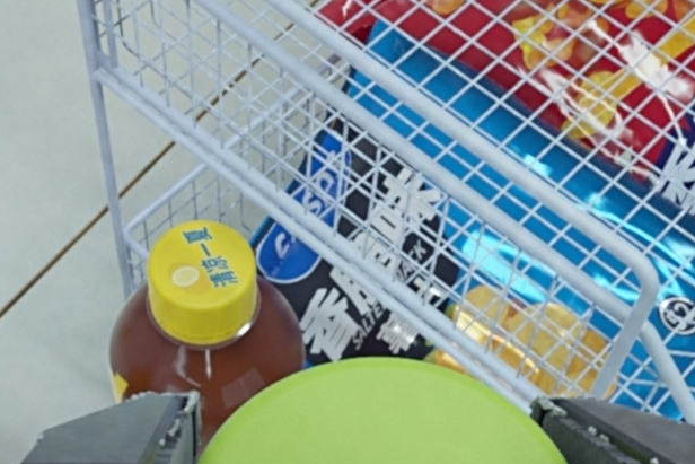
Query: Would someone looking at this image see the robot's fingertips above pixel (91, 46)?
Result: No
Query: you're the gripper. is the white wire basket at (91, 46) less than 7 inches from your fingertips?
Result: No
